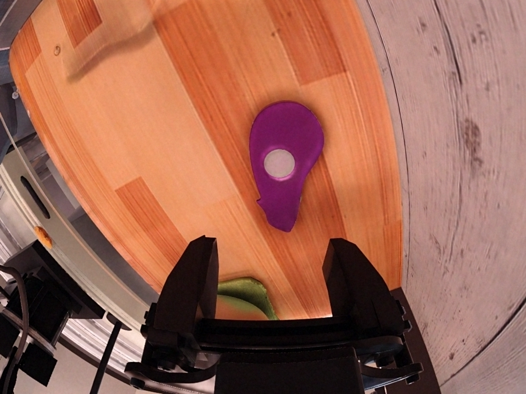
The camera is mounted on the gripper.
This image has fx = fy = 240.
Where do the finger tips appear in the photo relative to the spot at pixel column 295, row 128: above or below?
below
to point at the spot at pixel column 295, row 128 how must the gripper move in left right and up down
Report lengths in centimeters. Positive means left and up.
[-1.3, +4.8]
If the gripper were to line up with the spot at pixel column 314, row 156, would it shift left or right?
right
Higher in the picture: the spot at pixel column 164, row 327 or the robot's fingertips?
the robot's fingertips
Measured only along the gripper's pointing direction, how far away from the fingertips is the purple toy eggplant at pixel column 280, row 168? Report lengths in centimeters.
4.7
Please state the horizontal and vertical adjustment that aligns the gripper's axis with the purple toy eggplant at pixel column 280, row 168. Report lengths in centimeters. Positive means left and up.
[-0.5, +2.3]
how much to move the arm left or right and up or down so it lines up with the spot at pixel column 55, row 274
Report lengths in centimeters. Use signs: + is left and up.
[+28.2, -12.2]
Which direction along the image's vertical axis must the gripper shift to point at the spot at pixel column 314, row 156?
up
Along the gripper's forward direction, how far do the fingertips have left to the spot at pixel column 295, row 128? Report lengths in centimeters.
4.8
